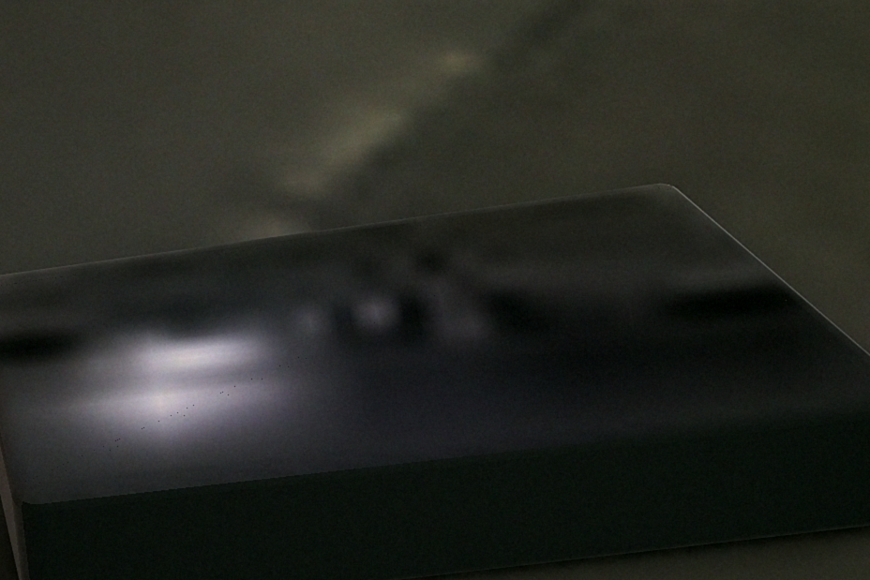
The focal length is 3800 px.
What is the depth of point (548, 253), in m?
0.604
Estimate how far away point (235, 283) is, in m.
0.599
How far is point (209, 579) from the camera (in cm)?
58.6
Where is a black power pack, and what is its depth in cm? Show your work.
Position in the image: (496, 407)
Endpoints: (417, 216), (458, 572)
Apparent size = √((458 - 417)² + (572 - 216)²) = 358 px
Actual size ≈ 5.8 cm
Distance = focal length · actual size / apparent size = 3800 · 5.8 / 358 = 61.6 cm
